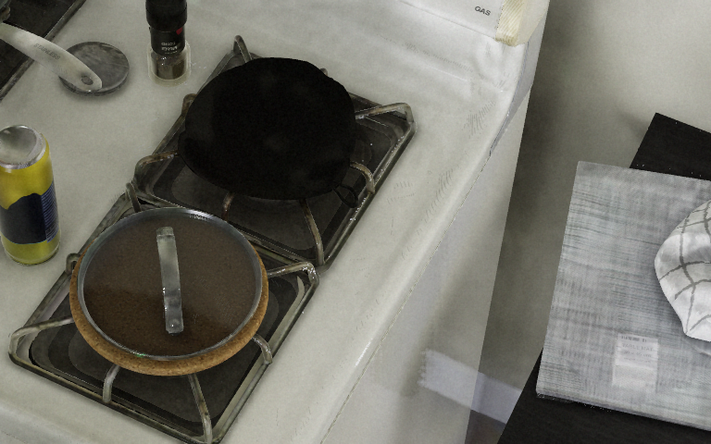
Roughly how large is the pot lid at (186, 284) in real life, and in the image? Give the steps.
Physical span ≈ 16.7 cm
Edge pixels: (77, 284), (261, 284)
Span in the image = 261 − 77 = 184 px
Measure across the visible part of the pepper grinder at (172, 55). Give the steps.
Physical span ≈ 4.5 cm
Edge pixels: (147, 57), (191, 54)
Span in the image = √((191 − 147)² + (57 − 54)²) = 44 px
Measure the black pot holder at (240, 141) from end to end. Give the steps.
Physical span ≈ 16.9 cm
Edge pixels: (185, 119), (356, 136)
Span in the image = √((356 − 185)² + (136 − 119)²) = 172 px
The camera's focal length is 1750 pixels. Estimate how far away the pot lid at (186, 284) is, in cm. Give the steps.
Depth = focal length × physical span ÷ span in the image = 1750 × 16.7 ÷ 184 = 158.8 cm
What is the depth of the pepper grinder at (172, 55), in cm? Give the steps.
Depth = focal length × physical span ÷ span in the image = 1750 × 4.5 ÷ 44 = 179.0 cm
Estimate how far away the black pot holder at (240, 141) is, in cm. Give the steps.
Depth = focal length × physical span ÷ span in the image = 1750 × 16.9 ÷ 172 = 171.9 cm
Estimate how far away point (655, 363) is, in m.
1.82
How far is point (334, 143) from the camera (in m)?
1.71
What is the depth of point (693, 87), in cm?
199.8
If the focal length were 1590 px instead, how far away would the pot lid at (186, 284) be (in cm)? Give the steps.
Depth = focal length × physical span ÷ span in the image = 1590 × 16.7 ÷ 184 = 144.3 cm
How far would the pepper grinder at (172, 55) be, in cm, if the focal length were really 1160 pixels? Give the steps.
Depth = focal length × physical span ÷ span in the image = 1160 × 4.5 ÷ 44 = 118.6 cm
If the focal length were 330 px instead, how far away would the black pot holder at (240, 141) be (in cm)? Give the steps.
Depth = focal length × physical span ÷ span in the image = 330 × 16.9 ÷ 172 = 32.4 cm
